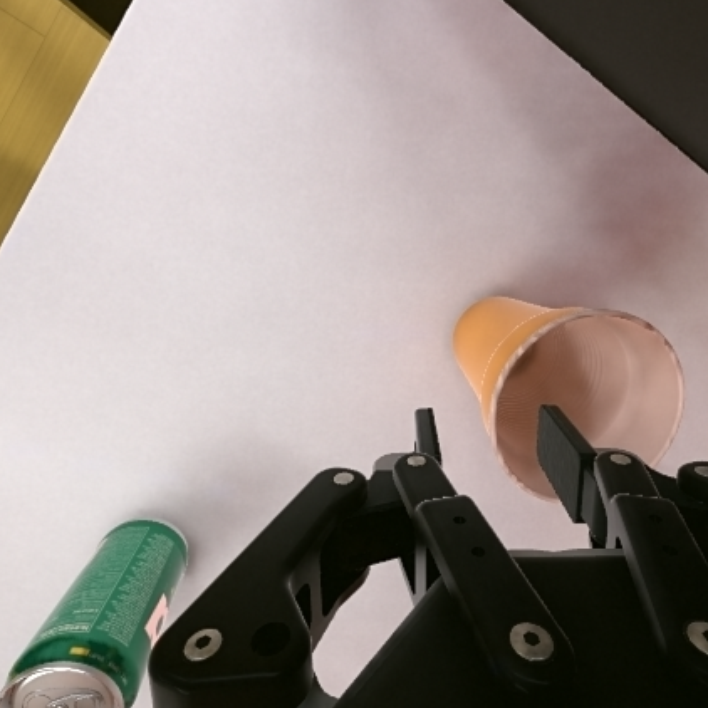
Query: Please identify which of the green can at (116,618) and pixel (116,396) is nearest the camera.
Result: green can at (116,618)
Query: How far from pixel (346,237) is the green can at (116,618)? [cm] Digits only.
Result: 22.6
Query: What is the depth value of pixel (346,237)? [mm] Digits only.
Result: 276
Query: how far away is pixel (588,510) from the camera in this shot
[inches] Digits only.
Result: 4.9
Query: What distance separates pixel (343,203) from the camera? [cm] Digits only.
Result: 27.0
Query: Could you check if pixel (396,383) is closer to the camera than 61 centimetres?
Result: yes
